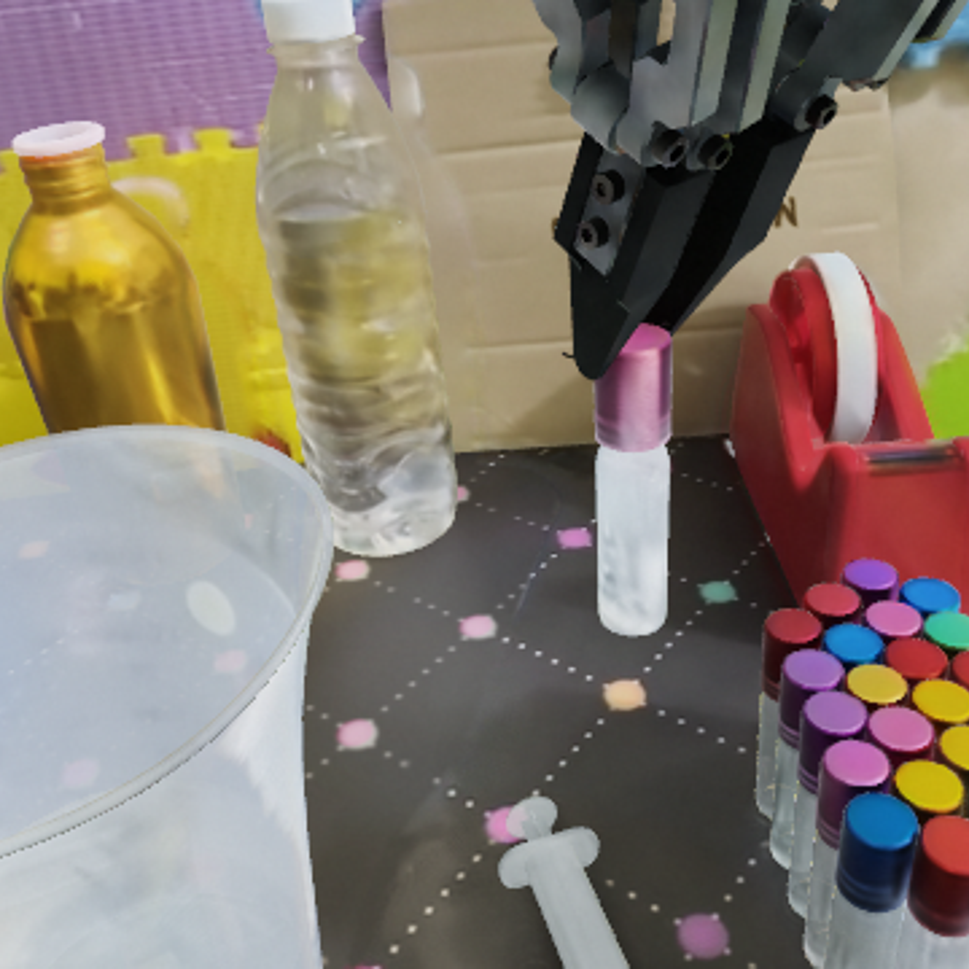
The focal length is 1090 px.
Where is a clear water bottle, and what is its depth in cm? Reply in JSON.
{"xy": [397, 488], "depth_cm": 46.3}
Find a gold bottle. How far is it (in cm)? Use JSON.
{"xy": [122, 335], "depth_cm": 41.9}
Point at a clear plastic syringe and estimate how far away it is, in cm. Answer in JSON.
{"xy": [534, 862], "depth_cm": 32.7}
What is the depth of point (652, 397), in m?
0.231
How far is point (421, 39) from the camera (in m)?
0.486
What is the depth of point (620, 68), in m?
0.180
